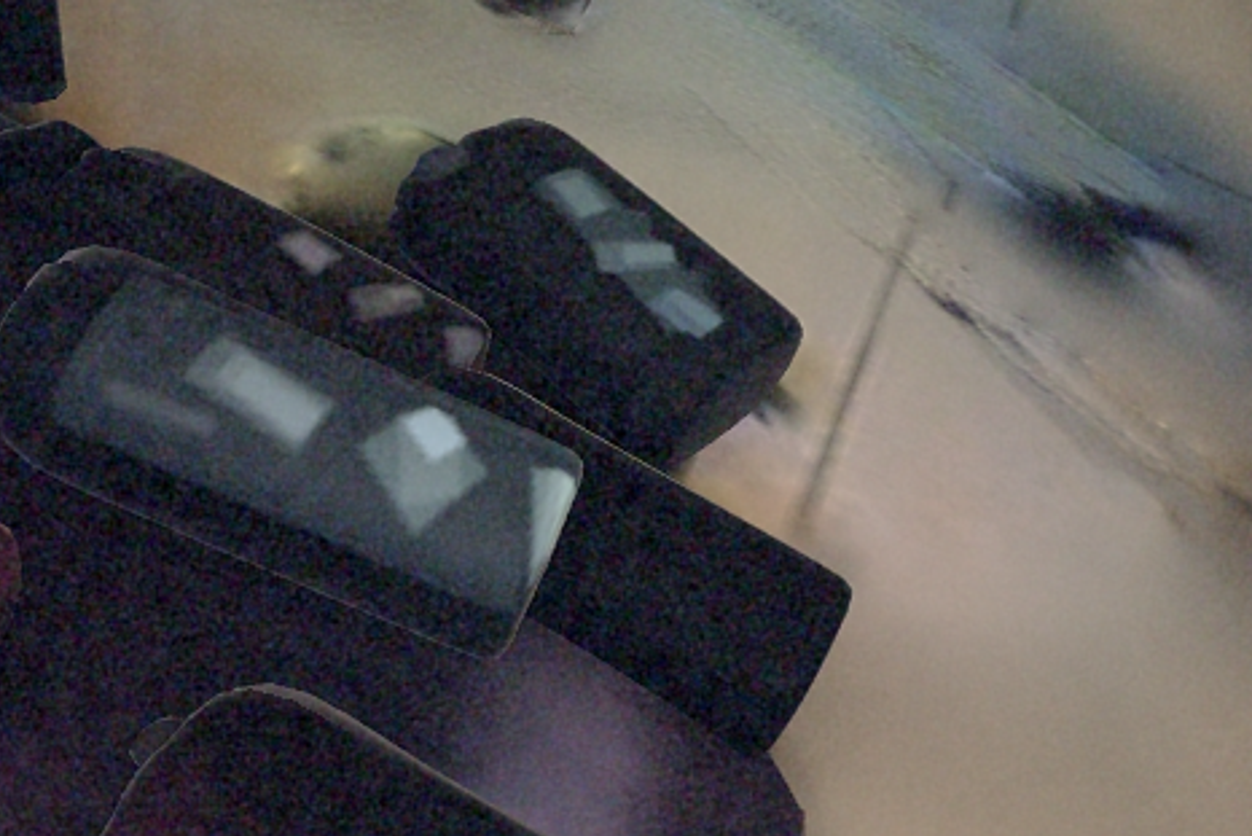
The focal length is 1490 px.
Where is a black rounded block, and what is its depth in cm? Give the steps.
Pixel: (705, 364)
Endpoints: (433, 145), (747, 413)
Apparent size = √((747 − 433)² + (413 − 145)²) = 413 px
Real size ≈ 15.5 cm
Distance = focal length × real size ÷ apparent size = 1490 × 15.5 ÷ 413 = 55.9 cm
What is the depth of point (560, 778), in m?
0.418
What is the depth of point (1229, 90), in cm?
89.3
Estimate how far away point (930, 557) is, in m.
0.580
